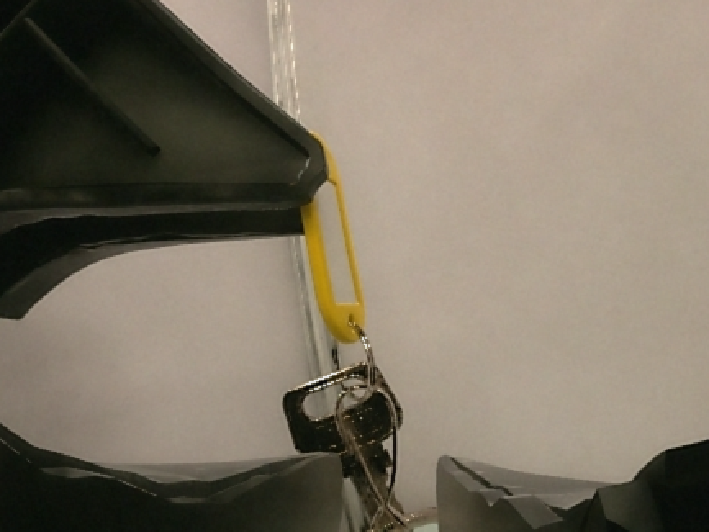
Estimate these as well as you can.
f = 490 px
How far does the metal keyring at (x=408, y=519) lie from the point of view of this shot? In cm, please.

10 centimeters.

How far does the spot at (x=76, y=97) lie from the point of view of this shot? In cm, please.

10 centimeters.

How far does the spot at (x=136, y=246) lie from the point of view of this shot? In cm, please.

13 centimeters.

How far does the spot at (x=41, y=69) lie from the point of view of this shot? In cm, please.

10 centimeters.

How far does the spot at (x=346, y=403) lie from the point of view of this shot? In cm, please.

58 centimeters.

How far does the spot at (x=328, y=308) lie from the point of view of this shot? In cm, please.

9 centimeters.

